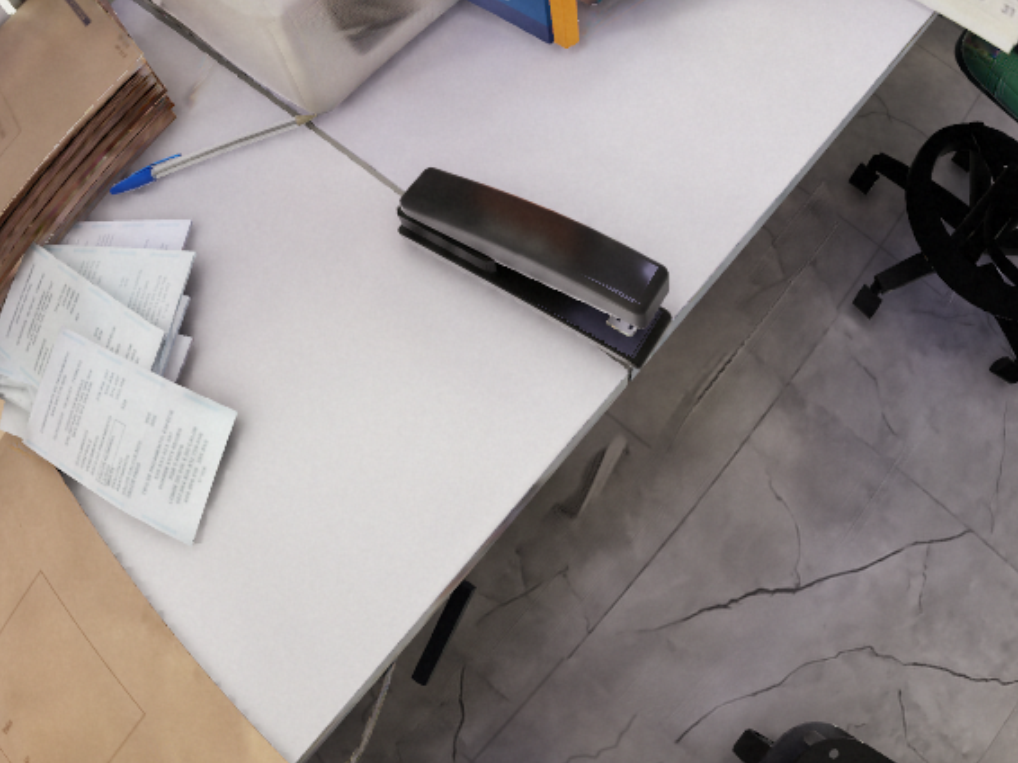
Operator: How big is the black stapler at (446,220) along its longest side (cm)?
Robot: 15.3 centimeters
